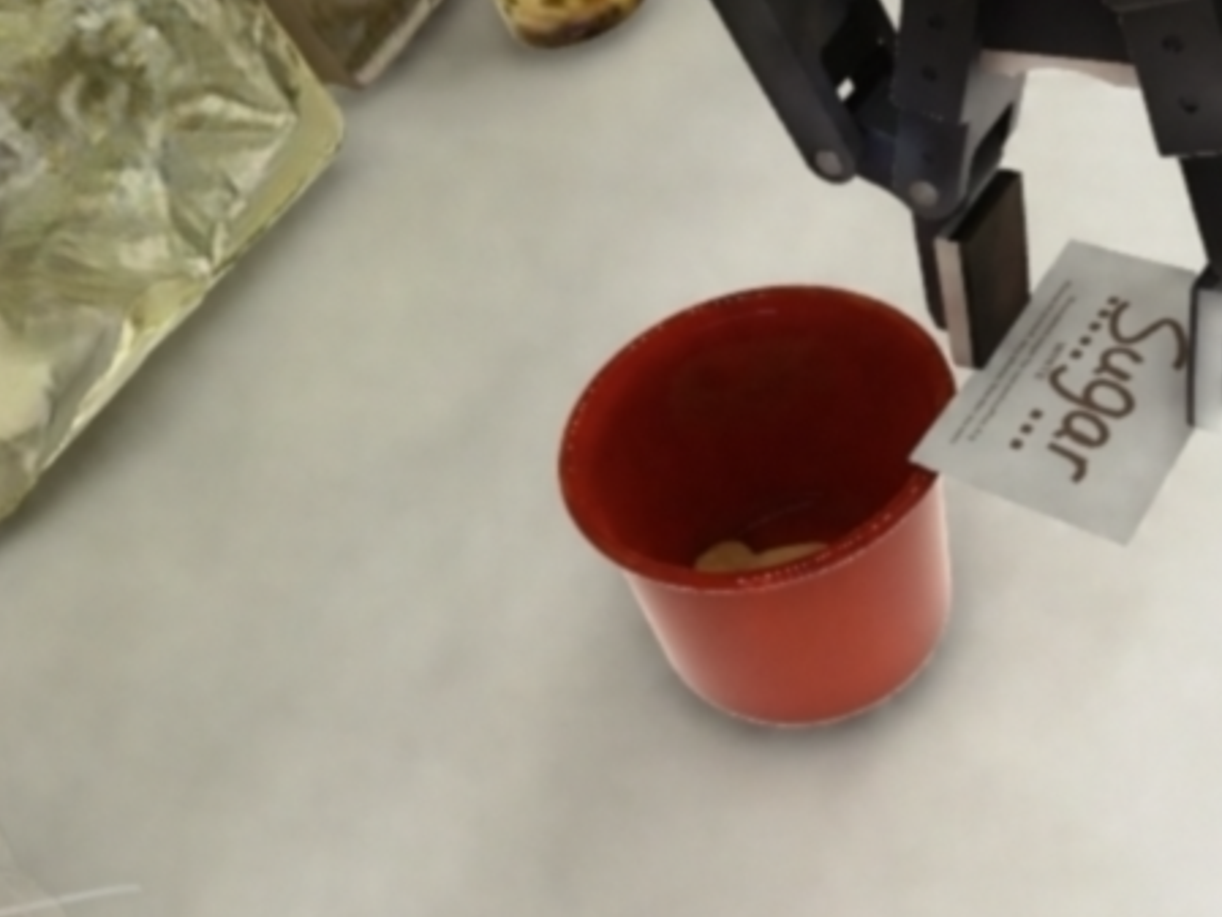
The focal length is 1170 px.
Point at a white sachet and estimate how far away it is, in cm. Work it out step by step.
Pixel: (1087, 360)
Opposite edges: (1004, 337), (1186, 442)
Size in pixels = √((1186 − 1004)² + (442 − 337)²) = 210 px
Actual size ≈ 4.2 cm
Depth = focal length × actual size ÷ size in pixels = 1170 × 4.2 ÷ 210 = 23.4 cm
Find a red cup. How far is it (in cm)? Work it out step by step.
Pixel: (738, 425)
Opposite edges: (746, 717), (763, 286)
Size in pixels = √((763 − 746)² + (717 − 286)²) = 431 px
Actual size ≈ 10.8 cm
Depth = focal length × actual size ÷ size in pixels = 1170 × 10.8 ÷ 431 = 29.3 cm
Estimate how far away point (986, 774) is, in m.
0.281
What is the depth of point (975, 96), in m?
0.187
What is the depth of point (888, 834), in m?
0.280
